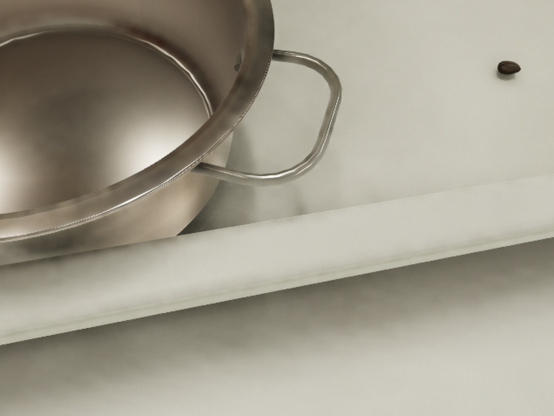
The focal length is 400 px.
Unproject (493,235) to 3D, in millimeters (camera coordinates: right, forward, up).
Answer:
(40, 81, -5)

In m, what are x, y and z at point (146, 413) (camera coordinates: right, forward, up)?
(-0.028, 0.080, -0.044)

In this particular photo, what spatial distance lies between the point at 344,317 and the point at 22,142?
94 mm

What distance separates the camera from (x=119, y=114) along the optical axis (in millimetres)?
106

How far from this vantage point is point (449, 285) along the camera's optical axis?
110 mm

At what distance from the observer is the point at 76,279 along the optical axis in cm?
6.0

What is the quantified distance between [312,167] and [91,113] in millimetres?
71

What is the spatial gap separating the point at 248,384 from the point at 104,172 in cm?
6.2

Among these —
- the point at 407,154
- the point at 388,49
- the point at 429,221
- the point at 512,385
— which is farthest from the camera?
the point at 388,49

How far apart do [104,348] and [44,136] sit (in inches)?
2.27

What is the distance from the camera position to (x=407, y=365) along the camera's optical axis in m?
0.098

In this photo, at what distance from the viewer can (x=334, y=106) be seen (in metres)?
0.075

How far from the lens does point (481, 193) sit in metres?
0.085

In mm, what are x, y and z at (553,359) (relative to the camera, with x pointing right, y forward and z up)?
(65, 106, -37)

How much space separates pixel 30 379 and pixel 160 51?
0.320 feet

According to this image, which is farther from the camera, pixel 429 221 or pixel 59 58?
pixel 59 58

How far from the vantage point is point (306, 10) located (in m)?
0.145

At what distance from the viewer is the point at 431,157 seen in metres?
0.123

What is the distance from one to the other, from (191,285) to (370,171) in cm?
7.0

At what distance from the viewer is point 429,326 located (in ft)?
0.340

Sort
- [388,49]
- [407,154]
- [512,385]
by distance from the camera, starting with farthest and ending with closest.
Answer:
[388,49] → [407,154] → [512,385]

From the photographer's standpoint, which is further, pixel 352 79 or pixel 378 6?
pixel 378 6

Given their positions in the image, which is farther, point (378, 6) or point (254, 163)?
point (378, 6)
